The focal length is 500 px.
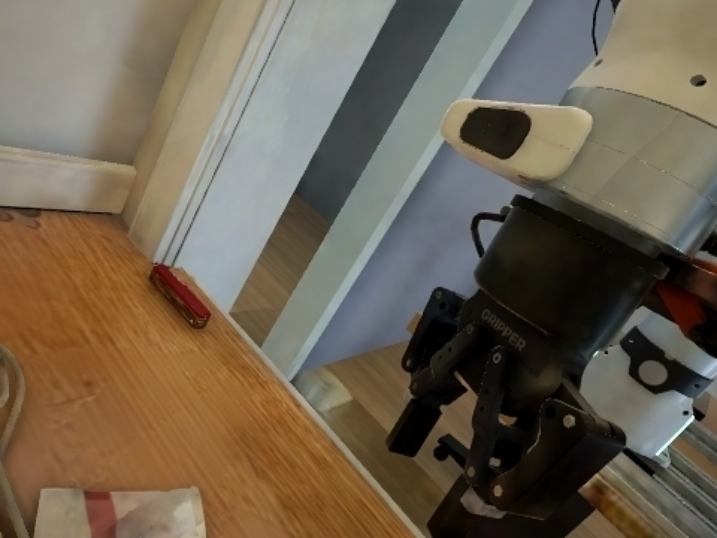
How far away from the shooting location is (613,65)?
224mm

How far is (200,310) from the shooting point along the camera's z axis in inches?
19.01

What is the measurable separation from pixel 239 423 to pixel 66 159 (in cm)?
33.4

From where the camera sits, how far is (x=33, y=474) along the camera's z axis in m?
0.286

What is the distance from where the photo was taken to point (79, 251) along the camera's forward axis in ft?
1.598

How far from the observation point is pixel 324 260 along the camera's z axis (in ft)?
5.293

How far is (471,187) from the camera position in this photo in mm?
1873

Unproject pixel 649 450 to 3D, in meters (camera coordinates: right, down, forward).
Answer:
(0.412, 0.259, 0.739)

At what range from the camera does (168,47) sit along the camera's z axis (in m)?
0.519

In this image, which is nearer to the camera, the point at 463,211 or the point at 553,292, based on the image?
the point at 553,292

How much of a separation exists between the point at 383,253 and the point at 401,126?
432 mm

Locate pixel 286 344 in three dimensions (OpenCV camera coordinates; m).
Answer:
(-0.254, 0.263, 1.714)

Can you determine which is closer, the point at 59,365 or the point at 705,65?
the point at 705,65

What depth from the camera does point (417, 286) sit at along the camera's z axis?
2151 millimetres

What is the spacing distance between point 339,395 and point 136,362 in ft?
4.916

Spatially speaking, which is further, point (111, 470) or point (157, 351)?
point (157, 351)

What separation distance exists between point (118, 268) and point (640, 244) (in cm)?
46.1
